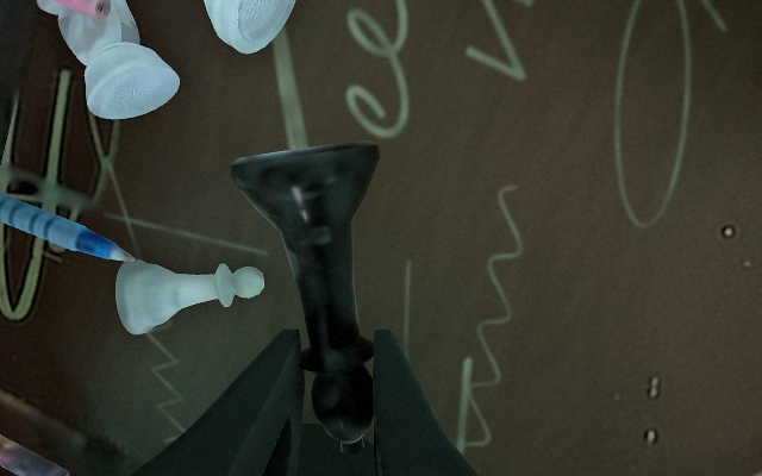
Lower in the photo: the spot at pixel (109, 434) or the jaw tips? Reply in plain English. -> The spot at pixel (109, 434) is lower in the photo.
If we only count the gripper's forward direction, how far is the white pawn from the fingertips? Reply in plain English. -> The approach-axis offset between the TCP and the white pawn is 42 mm.
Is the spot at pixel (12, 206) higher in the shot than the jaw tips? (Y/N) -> Y.
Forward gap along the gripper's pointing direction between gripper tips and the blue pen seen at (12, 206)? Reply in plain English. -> The approach-axis offset between the TCP and the blue pen seen at (12, 206) is 54 mm.
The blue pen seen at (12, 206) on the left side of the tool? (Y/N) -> Y
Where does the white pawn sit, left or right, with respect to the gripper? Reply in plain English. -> In the photo, the white pawn is found to the left of the gripper.
